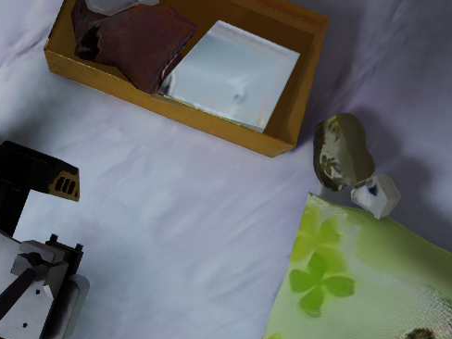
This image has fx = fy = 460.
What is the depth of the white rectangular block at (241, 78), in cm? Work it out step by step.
Actual size ≈ 14.0 cm
Opposite edges: (186, 55), (280, 94)
Size in the image = √((280 - 186)² + (94 - 55)²) = 102 px
Depth = focal length · actual size / size in the image = 460 · 14.0 / 102 = 63.1 cm
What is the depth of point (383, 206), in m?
0.570
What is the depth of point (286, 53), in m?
0.624
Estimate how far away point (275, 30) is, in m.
0.676
